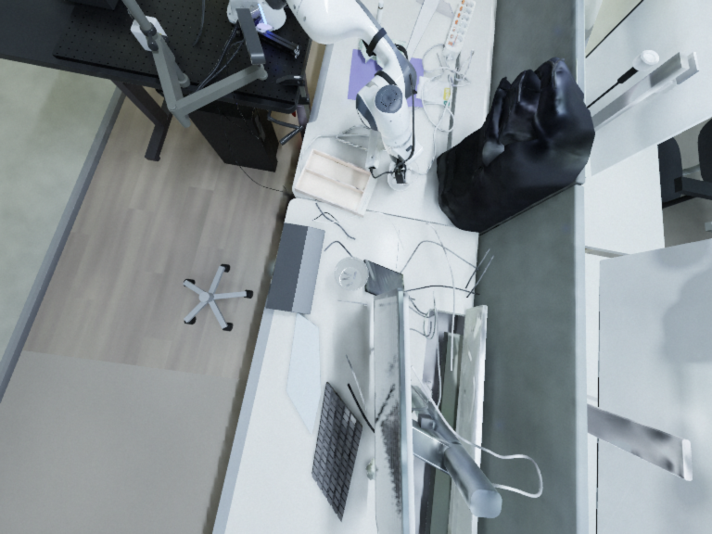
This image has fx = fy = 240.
estimated depth of the dark grey box at 292,261: 833 mm.
depth of the white power strip at 455,44: 1065 mm.
farther from camera (the monitor at 400,430 vs the black bag at 541,105): The black bag.
the wooden tray at 344,183 distance from the white power strip at 455,44: 830 mm.
estimated depth of the pale flat sheet at 307,379: 809 mm.
